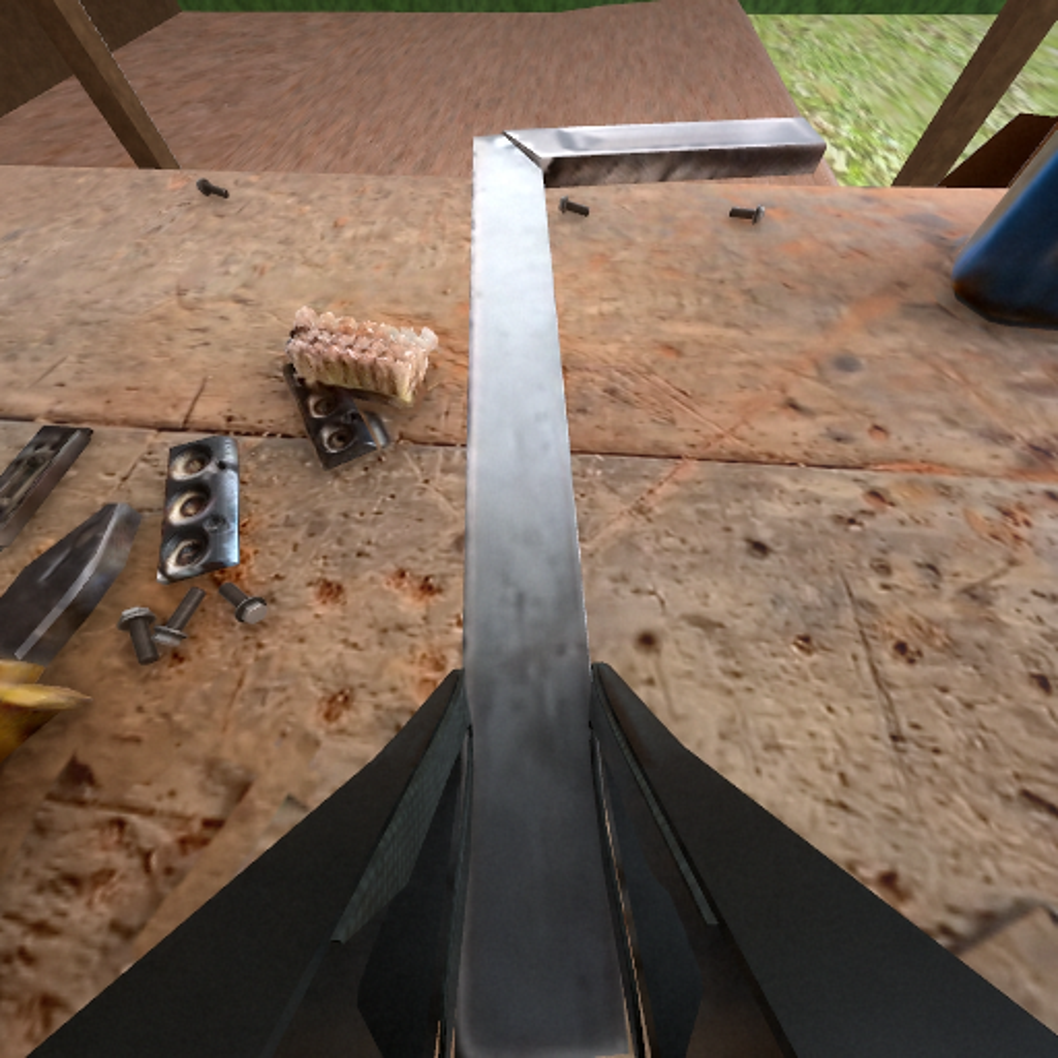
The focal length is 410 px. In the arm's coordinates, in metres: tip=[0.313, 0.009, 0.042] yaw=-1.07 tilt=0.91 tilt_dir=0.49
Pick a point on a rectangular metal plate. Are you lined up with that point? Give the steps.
Rectangular metal plate: pixel (34, 480)
Spot straight below the gripper: (531, 716)
Offset right in the image ≈ -0.271 m
Offset up in the image ≈ 0.132 m
Image right, in the arm's axes = (cos(yaw), sin(yaw)) = (cos(-1.07), sin(-1.07)) = (0.480, -0.877)
Image up, in the arm's axes = (-sin(yaw), cos(yaw)) = (0.877, 0.480)
Move = offset right × image right + offset up × image up = -0.271 × (0.480, -0.877) + 0.132 × (0.877, 0.480) = (-0.014, 0.301) m
New position = tip + move = (0.313, 0.009) + (-0.014, 0.301) = (0.299, 0.310) m
Distance to move = √((-0.014)² + 0.301²) = 0.301 m
Lined up (within 0.02 m)? 0.301 ≥ 0.02, so no
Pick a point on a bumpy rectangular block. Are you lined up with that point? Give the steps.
Bumpy rectangular block: pixel (325, 354)
Spot straight below the gripper: (531, 716)
Offset right in the image ≈ -0.106 m
Offset up in the image ≈ 0.189 m
Image right, in the arm's axes = (cos(yaw), sin(yaw)) = (cos(-1.07), sin(-1.07)) = (0.480, -0.877)
Image up, in the arm's axes = (-sin(yaw), cos(yaw)) = (0.877, 0.480)
Move = offset right × image right + offset up × image up = -0.106 × (0.480, -0.877) + 0.189 × (0.877, 0.480) = (0.115, 0.184) m
New position = tip + move = (0.313, 0.009) + (0.115, 0.184) = (0.428, 0.193) m
Distance to move = √(0.115² + 0.184²) = 0.217 m
Lined up (within 0.02 m)? 0.217 ≥ 0.02, so no
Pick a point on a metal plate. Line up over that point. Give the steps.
Metal plate: pixel (213, 459)
Spot straight below the gripper: (531, 716)
Offset right in the image ≈ -0.169 m
Offset up in the image ≈ 0.137 m
Image right, in the arm's axes = (cos(yaw), sin(yaw)) = (cos(-1.07), sin(-1.07)) = (0.480, -0.877)
Image up, in the arm's axes = (-sin(yaw), cos(yaw)) = (0.877, 0.480)
Move = offset right × image right + offset up × image up = -0.169 × (0.480, -0.877) + 0.137 × (0.877, 0.480) = (0.039, 0.214) m
New position = tip + move = (0.313, 0.009) + (0.039, 0.214) = (0.352, 0.223) m
Distance to move = √(0.039² + 0.214²) = 0.218 m
Lined up already (within 0.02 m)? 0.218 ≥ 0.02, so no
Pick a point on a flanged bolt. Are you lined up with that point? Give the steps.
Flanged bolt: pixel (135, 623)
Spot straight below the gripper: (531, 716)
Offset right in the image ≈ -0.176 m
Offset up in the image ≈ 0.046 m
Image right, in the arm's axes = (cos(yaw), sin(yaw)) = (cos(-1.07), sin(-1.07)) = (0.480, -0.877)
Image up, in the arm's axes = (-sin(yaw), cos(yaw)) = (0.877, 0.480)
Move = offset right × image right + offset up × image up = -0.176 × (0.480, -0.877) + 0.046 × (0.877, 0.480) = (-0.044, 0.176) m
New position = tip + move = (0.313, 0.009) + (-0.044, 0.176) = (0.269, 0.185) m
Distance to move = √((-0.044)² + 0.176²) = 0.181 m
Lined up (within 0.02 m)? 0.181 ≥ 0.02, so no
